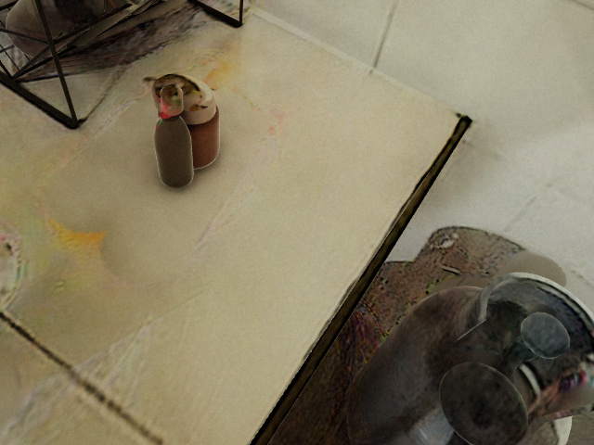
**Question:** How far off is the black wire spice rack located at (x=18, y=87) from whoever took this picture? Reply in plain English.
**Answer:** It's 56.6 cm away.

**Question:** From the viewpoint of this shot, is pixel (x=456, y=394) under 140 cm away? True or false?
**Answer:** True

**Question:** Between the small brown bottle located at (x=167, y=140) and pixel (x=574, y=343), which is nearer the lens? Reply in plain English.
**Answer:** The small brown bottle located at (x=167, y=140), I think.

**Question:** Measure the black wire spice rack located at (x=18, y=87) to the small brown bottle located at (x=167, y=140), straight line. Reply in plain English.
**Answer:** They're about 26.8 cm apart.

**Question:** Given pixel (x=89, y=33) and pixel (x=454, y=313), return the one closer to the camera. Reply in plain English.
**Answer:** Pixel (x=89, y=33) is in front.

